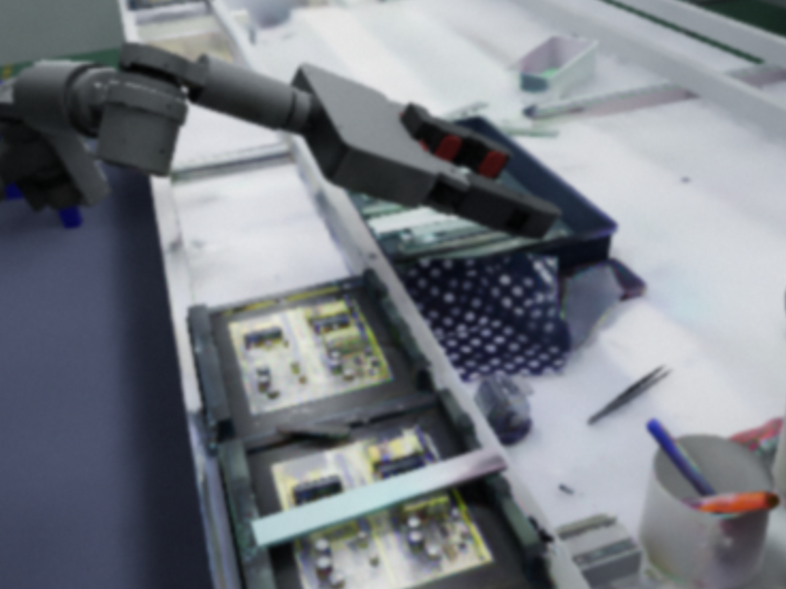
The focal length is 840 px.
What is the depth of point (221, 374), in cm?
74.6
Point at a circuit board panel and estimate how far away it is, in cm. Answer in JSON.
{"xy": [344, 357], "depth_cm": 78.3}
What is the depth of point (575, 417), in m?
0.80
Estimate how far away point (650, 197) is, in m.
1.16
